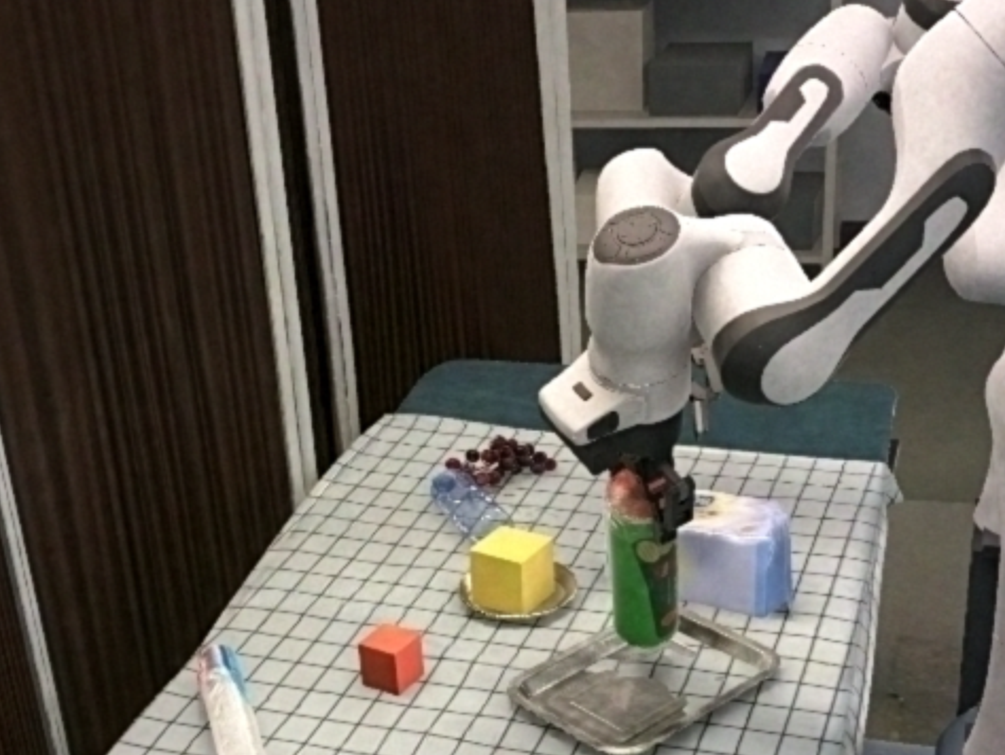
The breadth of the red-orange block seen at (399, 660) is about 7 centimetres.
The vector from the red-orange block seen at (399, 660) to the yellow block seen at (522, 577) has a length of 19 centimetres.
